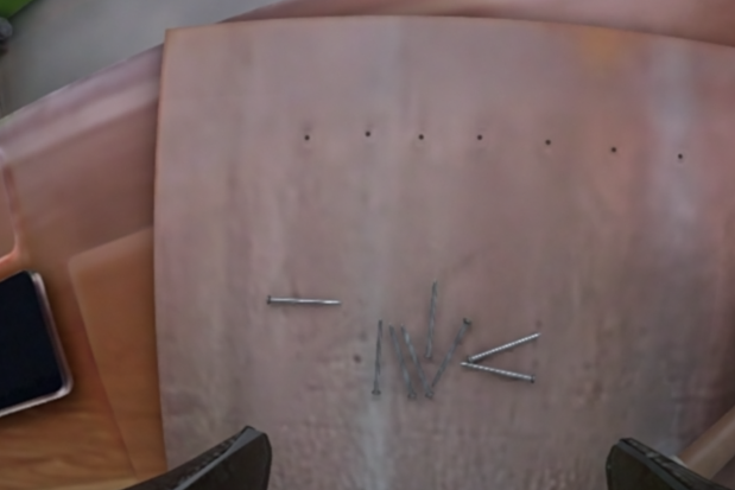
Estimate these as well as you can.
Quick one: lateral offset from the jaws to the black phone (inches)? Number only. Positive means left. +10.3
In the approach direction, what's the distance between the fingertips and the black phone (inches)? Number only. 4.6
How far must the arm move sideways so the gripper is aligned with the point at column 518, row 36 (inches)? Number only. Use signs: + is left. -1.5
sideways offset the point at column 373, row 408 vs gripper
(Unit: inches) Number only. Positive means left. +1.3
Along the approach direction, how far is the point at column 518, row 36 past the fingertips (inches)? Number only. 8.2
